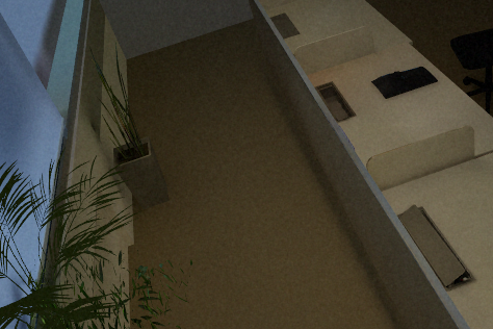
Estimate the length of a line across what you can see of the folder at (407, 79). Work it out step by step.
Actual span ~ 34.1 cm
Opposite edges: (378, 89), (430, 72)
Apparent span = sqrt((430 - 378)**2 + (89 - 72)**2) = 55 px
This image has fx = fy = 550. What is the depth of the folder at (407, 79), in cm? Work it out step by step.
Depth = focal length * actual span / apparent span = 550 * 34.1 / 55 = 341.0 cm
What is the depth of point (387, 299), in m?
3.116
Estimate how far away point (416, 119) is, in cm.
304.5
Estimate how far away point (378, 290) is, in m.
3.175
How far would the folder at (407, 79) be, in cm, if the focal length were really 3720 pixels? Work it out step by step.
Depth = focal length * actual span / apparent span = 3720 * 34.1 / 55 = 2306.4 cm
